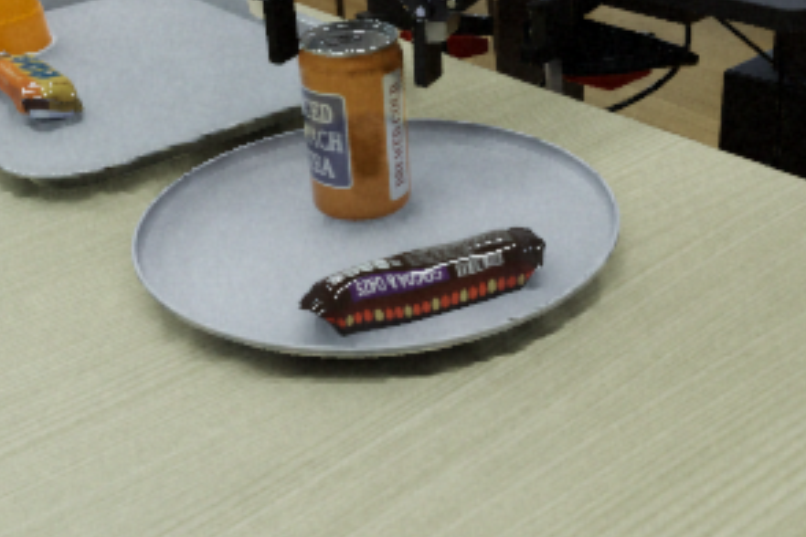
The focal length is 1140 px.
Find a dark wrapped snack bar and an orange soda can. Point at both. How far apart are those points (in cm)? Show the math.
Dark wrapped snack bar: at (426, 272), depth ≈ 55.7 cm
Orange soda can: at (335, 89), depth ≈ 60.0 cm
Gap across the image ≈ 10.6 cm
Depth gap = 60.0 - 55.7 = 4.3 cm
Straight-line distance = sqrt(gap across the image^2 + depth gap^2) = sqrt(10.6^2 + 4.3^2) = 11.4 cm
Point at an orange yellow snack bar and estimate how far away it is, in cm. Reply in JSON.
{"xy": [26, 72], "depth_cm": 82.3}
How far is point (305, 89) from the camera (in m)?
0.613
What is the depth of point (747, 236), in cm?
61.5
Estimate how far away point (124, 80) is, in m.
0.874
